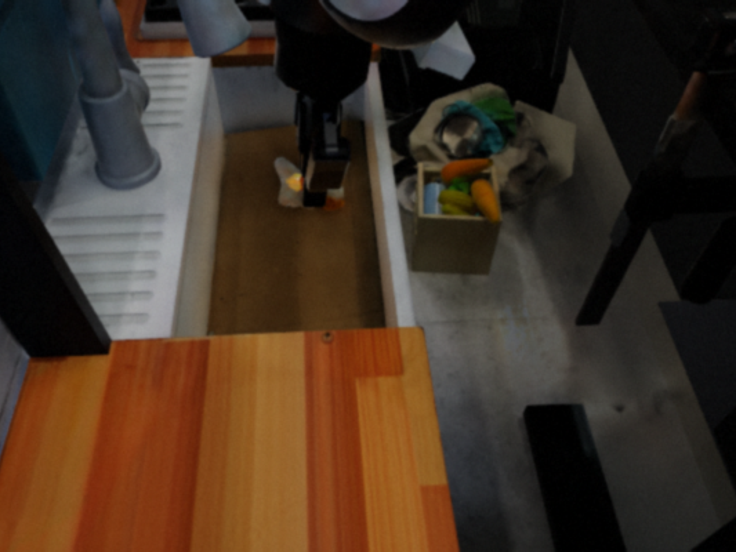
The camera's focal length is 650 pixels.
Can you tell how far the grey faucet @ (x=100, y=65) is from the camera (cm)? Number only. 42.7
What distance is pixel (x=601, y=142) from the camera at (cm)? Number only. 142.0
What depth does the camera see pixel (x=706, y=406) at (cm)? Number only. 102.2
I'm trying to figure out if pixel (x=648, y=319) or pixel (x=35, y=239) is closer to the camera. Which? pixel (x=35, y=239)
Given pixel (x=199, y=544) and pixel (x=623, y=540), return the one closer to the camera. pixel (x=199, y=544)
what is distance between the grey faucet @ (x=100, y=65) and pixel (x=669, y=505)
(Unit: cm) Number only. 90.8
please estimate depth for pixel (x=669, y=505)
(Unit: cm) Number only. 92.6
